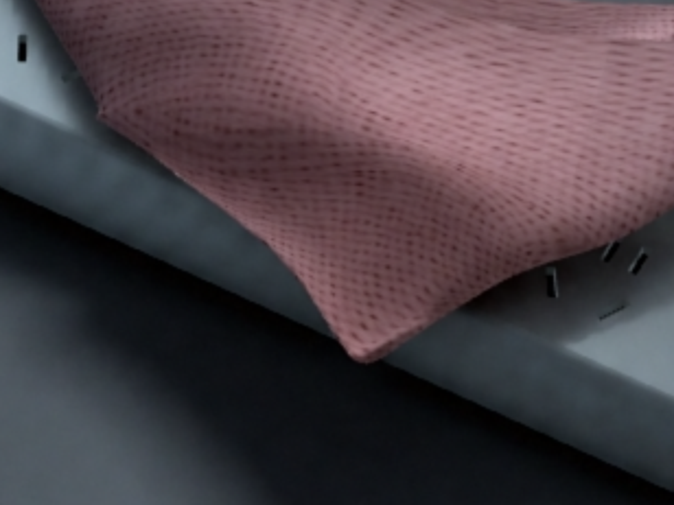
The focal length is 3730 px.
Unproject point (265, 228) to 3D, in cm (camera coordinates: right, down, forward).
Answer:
(-1.4, -0.5, 74.2)

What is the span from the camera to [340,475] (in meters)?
0.759

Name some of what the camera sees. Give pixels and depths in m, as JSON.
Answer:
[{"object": "pink cloth", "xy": [392, 200], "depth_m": 0.736}]

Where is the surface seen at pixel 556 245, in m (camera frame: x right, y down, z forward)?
(0.043, -0.001, 0.734)

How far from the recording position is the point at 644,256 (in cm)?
76.2

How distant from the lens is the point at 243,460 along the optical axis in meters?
0.760

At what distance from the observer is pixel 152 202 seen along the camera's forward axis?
774mm

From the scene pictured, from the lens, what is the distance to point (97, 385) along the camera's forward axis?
30.31 inches

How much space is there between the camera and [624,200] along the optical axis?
2.425 feet

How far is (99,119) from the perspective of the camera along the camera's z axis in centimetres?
76.3

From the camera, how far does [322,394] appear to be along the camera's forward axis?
0.771m
